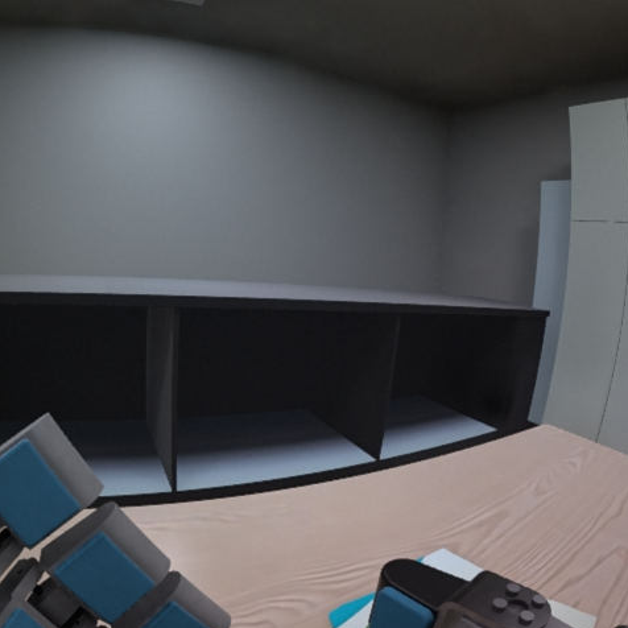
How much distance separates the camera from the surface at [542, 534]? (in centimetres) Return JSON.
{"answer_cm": 43.4}
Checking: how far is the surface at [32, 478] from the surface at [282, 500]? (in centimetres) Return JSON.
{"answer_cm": 46.9}
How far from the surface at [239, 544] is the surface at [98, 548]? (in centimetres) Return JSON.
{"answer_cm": 36.8}
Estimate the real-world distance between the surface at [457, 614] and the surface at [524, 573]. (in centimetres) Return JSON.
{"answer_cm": 39.1}
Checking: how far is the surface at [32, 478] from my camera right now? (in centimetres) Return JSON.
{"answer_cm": 7.8}
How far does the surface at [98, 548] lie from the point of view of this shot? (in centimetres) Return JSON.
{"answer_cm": 8.5}
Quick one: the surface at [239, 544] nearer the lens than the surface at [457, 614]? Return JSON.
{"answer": false}
